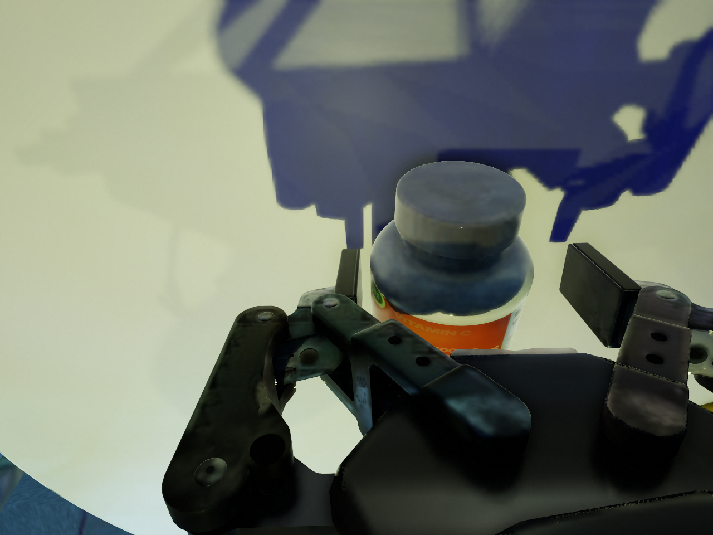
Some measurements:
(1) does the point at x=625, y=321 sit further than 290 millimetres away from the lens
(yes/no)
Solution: no
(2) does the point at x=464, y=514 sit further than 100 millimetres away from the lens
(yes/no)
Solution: no
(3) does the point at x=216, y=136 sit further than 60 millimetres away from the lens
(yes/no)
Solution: yes
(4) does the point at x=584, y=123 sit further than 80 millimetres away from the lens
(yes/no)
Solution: yes
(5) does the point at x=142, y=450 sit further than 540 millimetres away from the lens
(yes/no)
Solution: no
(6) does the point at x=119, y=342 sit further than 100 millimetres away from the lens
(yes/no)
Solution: yes
